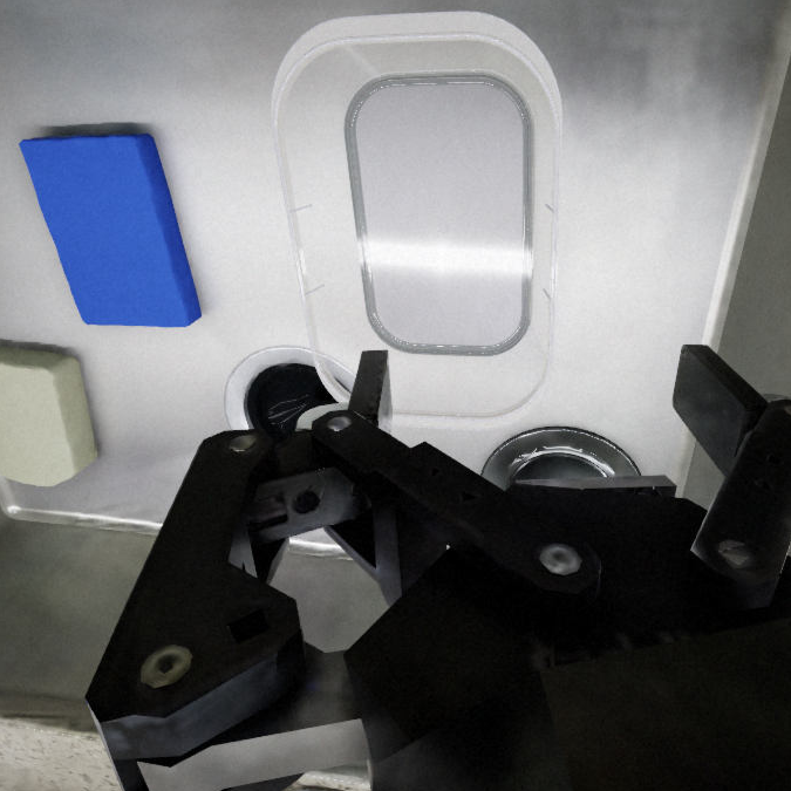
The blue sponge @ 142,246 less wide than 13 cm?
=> Yes.
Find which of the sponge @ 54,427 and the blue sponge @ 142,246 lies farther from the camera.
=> sponge
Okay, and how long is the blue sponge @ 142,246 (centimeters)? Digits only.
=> 11.3
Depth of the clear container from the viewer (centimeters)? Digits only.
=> 31.7
